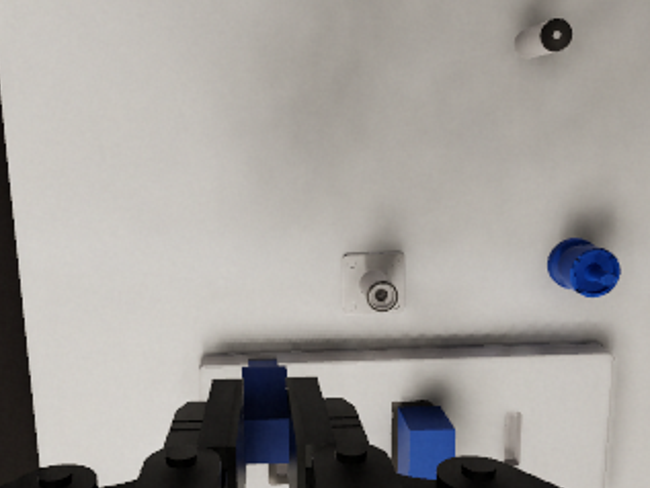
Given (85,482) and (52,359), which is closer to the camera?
(85,482)

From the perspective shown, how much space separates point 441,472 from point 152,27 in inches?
5.47

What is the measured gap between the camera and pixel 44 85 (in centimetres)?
18.9

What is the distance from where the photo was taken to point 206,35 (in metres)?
0.191

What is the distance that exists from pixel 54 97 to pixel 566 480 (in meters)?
0.181

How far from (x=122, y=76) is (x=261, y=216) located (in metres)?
0.053

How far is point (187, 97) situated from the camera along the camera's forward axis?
0.635 feet

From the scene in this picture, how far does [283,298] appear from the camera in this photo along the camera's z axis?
0.673ft

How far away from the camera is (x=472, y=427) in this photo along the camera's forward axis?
20.7 cm

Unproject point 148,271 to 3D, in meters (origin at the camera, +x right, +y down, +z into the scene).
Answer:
(-0.050, 0.008, 0.200)

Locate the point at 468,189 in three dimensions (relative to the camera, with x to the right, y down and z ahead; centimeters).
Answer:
(3.9, -1.5, 20.5)

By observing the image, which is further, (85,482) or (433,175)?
(433,175)

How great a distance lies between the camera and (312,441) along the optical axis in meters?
0.118

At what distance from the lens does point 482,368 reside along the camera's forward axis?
0.671 feet

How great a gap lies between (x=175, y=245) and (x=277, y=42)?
62 mm

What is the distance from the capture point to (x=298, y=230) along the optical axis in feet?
0.663
